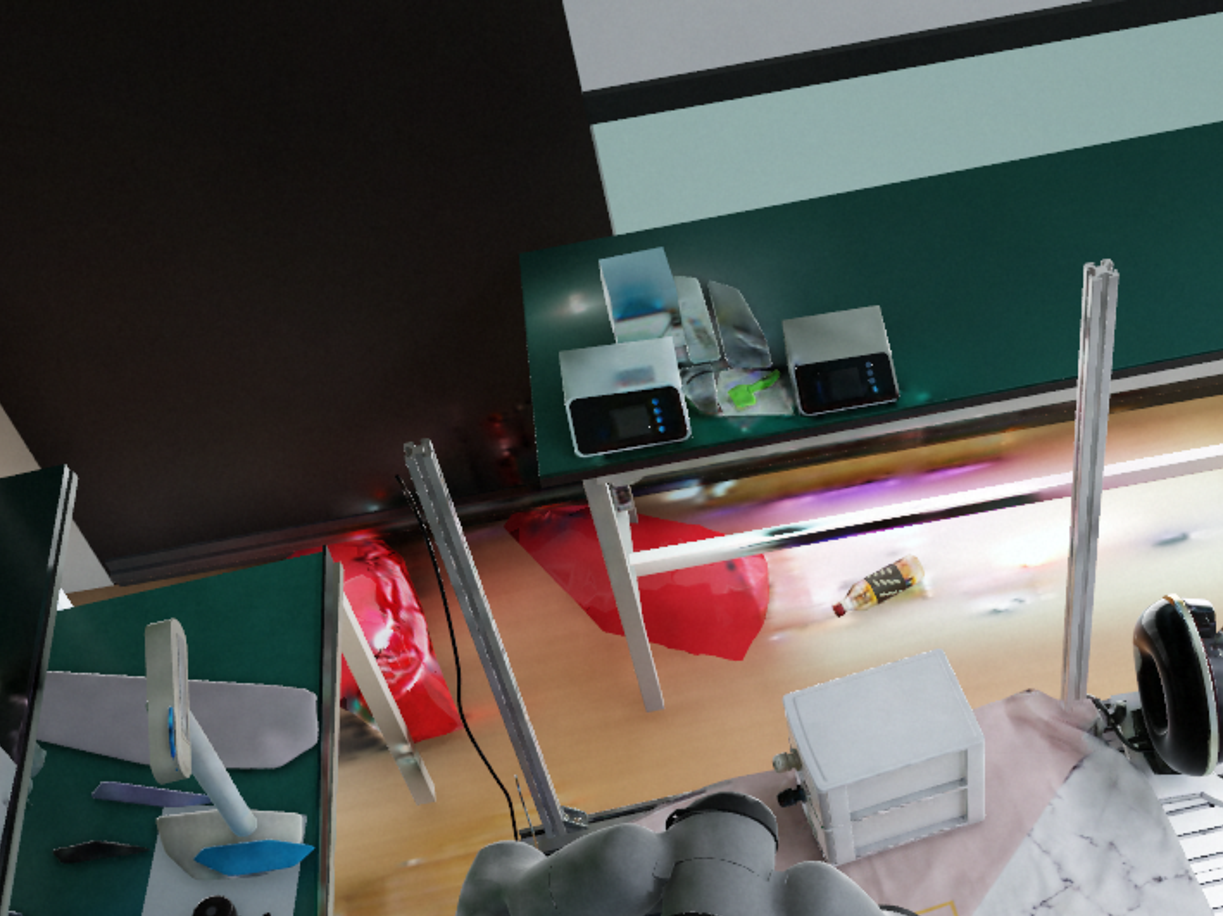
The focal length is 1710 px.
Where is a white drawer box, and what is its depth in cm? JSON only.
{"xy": [892, 730], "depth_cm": 231.5}
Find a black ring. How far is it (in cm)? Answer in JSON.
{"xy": [1196, 711], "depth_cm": 225.8}
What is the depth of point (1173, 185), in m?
3.25
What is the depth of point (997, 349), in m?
3.04
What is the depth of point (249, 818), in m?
2.53
